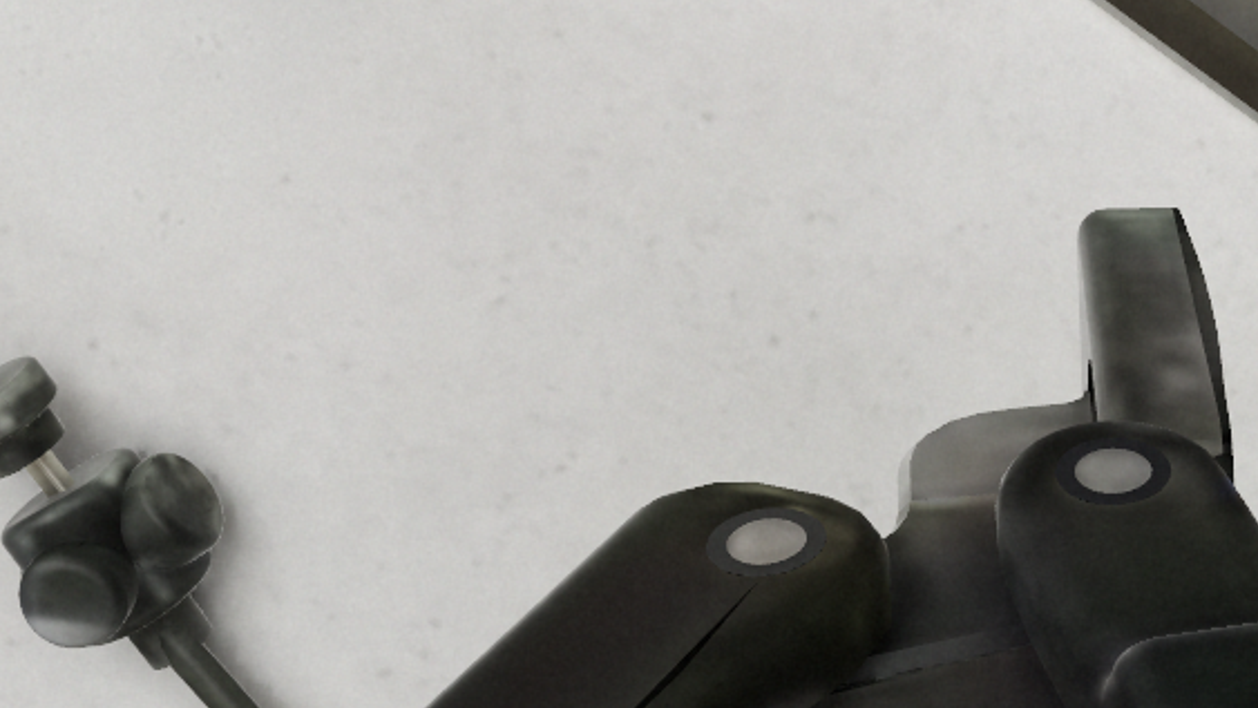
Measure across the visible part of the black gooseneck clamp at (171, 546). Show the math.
True size ≈ 4.0 cm
Edge pixels: (102, 645), (213, 487)
Apparent size = √((213 - 102)² + (645 - 487)²) = 193 px
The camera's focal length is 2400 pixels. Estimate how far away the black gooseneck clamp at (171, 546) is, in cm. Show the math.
Depth = focal length × true size / apparent size = 2400 × 4.0 / 193 = 49.7 cm
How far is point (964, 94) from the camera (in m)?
0.520
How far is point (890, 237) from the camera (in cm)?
52.5
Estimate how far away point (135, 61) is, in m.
0.528
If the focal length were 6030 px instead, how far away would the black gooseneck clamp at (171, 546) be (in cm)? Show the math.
Depth = focal length × true size / apparent size = 6030 × 4.0 / 193 = 125.0 cm
